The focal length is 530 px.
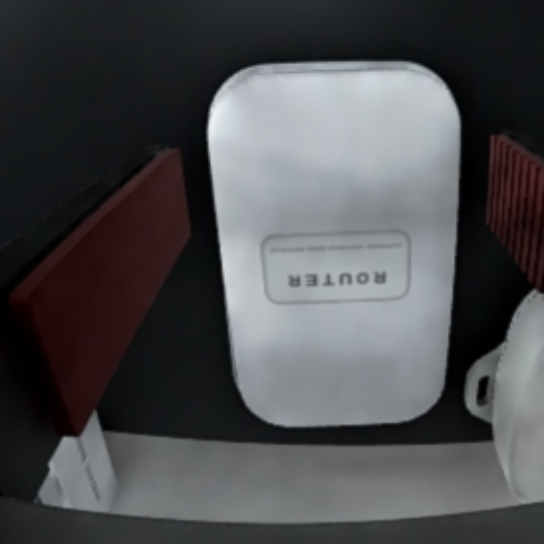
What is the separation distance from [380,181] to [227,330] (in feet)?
0.221

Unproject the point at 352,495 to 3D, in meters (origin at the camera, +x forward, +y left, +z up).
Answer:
(0.197, -0.031, -0.090)

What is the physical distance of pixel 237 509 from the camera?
0.193 m

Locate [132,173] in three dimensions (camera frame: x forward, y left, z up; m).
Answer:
(0.095, 0.026, 0.018)

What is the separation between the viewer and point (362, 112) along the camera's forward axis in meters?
0.121

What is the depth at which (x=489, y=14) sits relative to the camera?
11.5 centimetres

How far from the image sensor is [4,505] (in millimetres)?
27

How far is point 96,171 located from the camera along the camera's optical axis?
0.472 feet

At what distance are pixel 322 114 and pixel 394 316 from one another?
5.9 centimetres

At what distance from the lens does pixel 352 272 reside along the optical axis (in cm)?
13.9

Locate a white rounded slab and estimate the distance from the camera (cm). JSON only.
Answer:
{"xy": [251, 72], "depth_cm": 12.3}

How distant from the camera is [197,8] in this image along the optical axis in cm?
12.2

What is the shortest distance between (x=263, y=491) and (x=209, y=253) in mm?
107

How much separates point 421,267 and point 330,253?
0.025 m

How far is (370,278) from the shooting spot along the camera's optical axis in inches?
5.49
